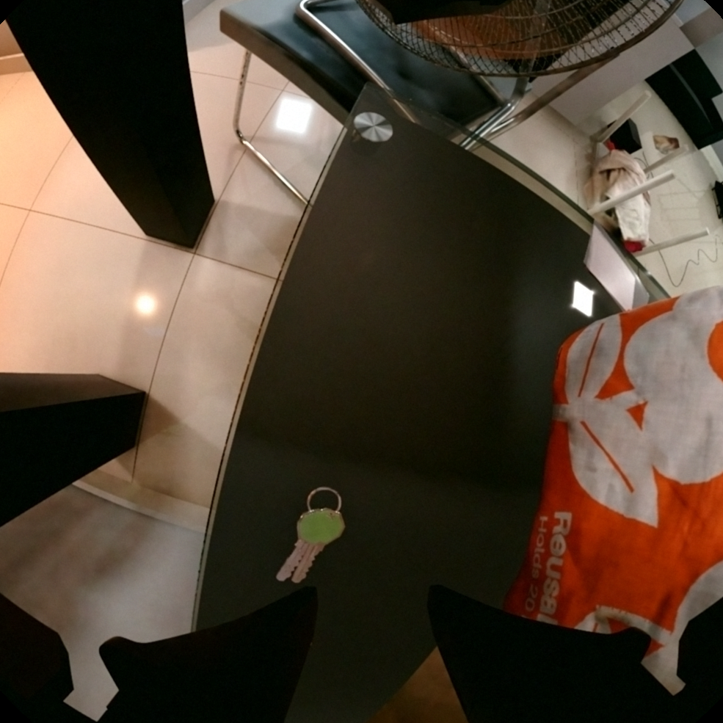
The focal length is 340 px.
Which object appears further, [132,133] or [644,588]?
[132,133]

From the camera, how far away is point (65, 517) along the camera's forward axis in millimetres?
410

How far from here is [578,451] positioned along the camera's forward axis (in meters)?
0.190

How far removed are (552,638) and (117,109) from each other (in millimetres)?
525

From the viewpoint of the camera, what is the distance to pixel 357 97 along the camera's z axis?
0.376 metres

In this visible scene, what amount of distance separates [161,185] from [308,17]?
14.55 inches

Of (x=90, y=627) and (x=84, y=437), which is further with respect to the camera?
(x=84, y=437)

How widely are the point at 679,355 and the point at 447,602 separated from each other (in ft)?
0.620

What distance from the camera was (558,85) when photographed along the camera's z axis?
370 mm

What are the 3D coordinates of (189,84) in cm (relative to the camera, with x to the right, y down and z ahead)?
(-26.0, -41.5, 34.2)

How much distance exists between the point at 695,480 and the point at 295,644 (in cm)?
19.2

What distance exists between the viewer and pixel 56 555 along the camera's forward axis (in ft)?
1.012

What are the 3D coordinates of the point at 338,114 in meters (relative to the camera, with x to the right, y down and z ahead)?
(-0.034, -0.365, 0.412)

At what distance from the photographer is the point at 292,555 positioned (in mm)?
178

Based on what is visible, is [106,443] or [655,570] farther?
[106,443]

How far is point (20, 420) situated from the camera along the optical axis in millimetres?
240

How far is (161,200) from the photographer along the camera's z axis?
0.487 metres
